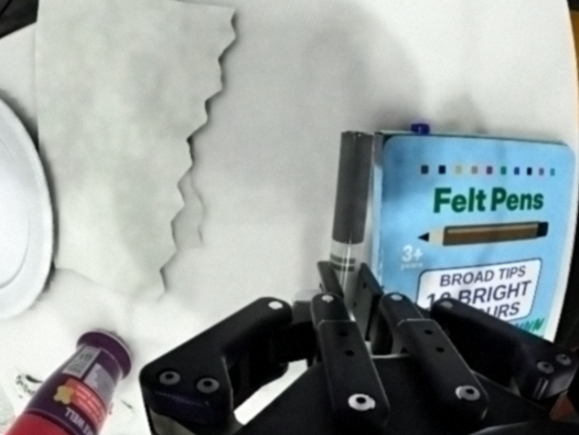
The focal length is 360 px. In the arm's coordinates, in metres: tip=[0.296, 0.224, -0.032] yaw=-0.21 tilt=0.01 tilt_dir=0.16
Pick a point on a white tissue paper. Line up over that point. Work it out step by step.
White tissue paper: pixel (106, 117)
Where the gripper would land: (322, 240)
Offset right in the picture ≈ -0.139 m
Offset up in the picture ≈ 0.077 m
Picture right, in the arm's axes = (cos(yaw), sin(yaw)) = (cos(-0.21), sin(-0.21)) = (0.978, -0.208)
Picture up, in the arm's axes = (-sin(yaw), cos(yaw)) = (0.208, 0.978)
Move = offset right · picture right + offset up · picture up = -0.139 · (0.978, -0.208) + 0.077 · (0.208, 0.978) = (-0.120, 0.104) m
Goal = tip + move = (0.296, 0.224) + (-0.120, 0.104) = (0.176, 0.328) m
Length of the move = √((-0.120)² + 0.104²) = 0.159 m
Already lined up (within 0.02 m)? 0.159 ≥ 0.02, so no
